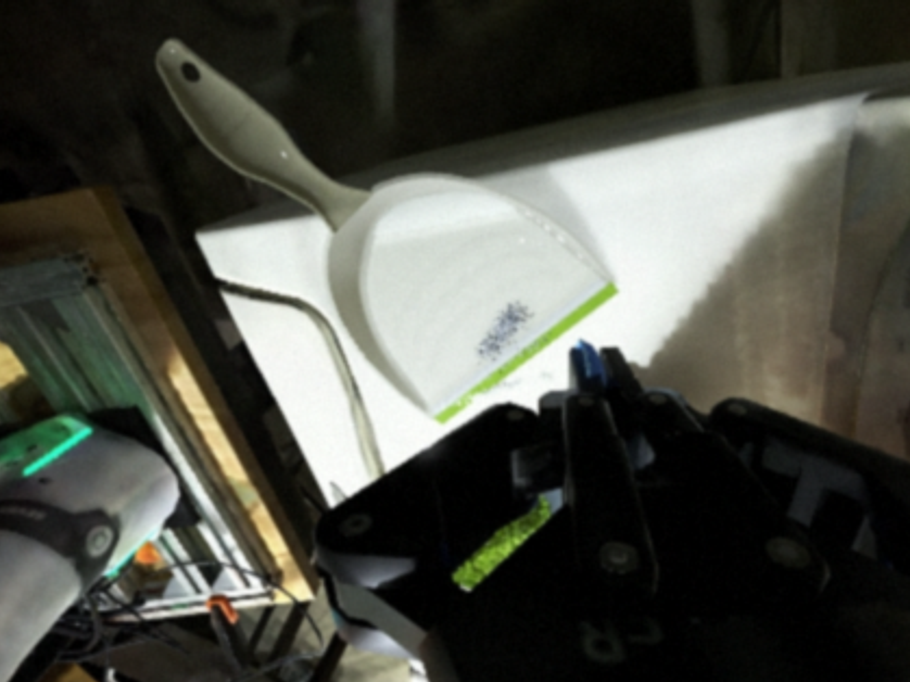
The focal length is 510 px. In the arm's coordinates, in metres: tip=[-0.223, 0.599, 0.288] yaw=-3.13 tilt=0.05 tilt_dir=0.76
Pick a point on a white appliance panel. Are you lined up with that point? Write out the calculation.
White appliance panel: pixel (276, 324)
Spot straight below the gripper: (553, 228)
Error right in the image: about -0.256 m
Error up in the image: about -0.098 m
Image right, in the arm's axes = (cos(yaw), sin(yaw)) = (cos(-3.13), sin(-3.13)) = (-1.000, -0.012)
Image up, in the arm's axes = (-sin(yaw), cos(yaw)) = (0.012, -1.000)
Move = error right * image right + error up * image up = -0.256 * (-1.000, -0.012) + (-0.098) * (0.012, -1.000) = (0.255, 0.101) m
Goal = tip + move = (-0.223, 0.599) + (0.255, 0.101) = (0.032, 0.700) m
Length of the move = sqrt(0.255^2 + 0.101^2) = 0.274 m
Lined up (within 0.02 m)? 0.274 >= 0.02, so no
